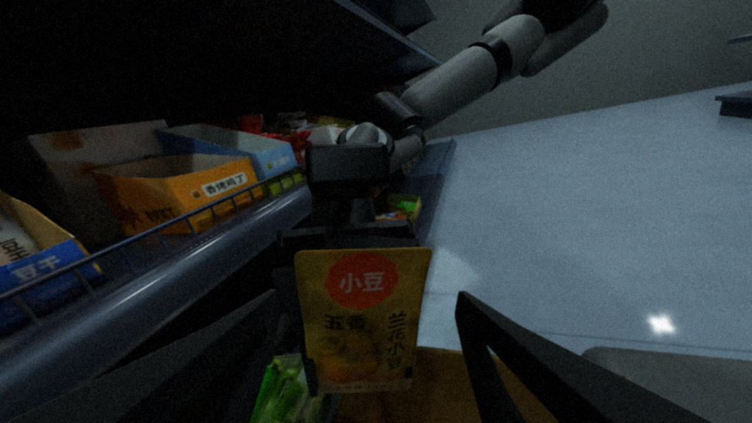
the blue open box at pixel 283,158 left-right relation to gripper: Left
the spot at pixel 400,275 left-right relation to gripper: Right
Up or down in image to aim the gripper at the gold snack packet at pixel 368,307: Down
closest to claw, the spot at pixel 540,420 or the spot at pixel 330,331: The spot at pixel 330,331
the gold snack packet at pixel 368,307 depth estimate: 13.6 cm
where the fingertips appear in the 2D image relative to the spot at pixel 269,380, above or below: Above
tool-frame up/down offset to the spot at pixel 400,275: 0.1 cm up
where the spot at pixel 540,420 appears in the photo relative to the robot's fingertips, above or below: Below
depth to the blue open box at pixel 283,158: 43.4 cm
